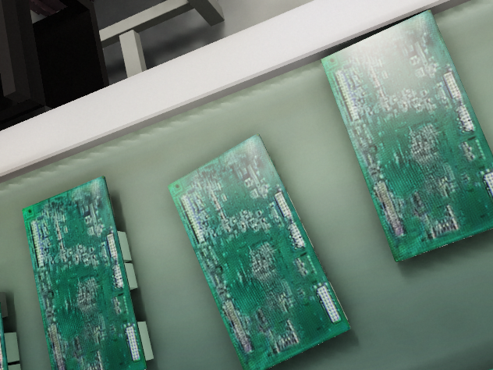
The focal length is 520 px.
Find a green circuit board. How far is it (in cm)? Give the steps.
Position in the image: (250, 257)
Edges: (208, 161), (299, 353)
Size in the image = √((299 − 208)² + (353 − 161)²) = 212 px
Actual size ≈ 16.4 cm
Depth = focal length × actual size ÷ size in the image = 520 × 16.4 ÷ 212 = 40.2 cm
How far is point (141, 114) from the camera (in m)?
0.444
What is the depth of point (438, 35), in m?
0.376
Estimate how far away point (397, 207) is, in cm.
36.9
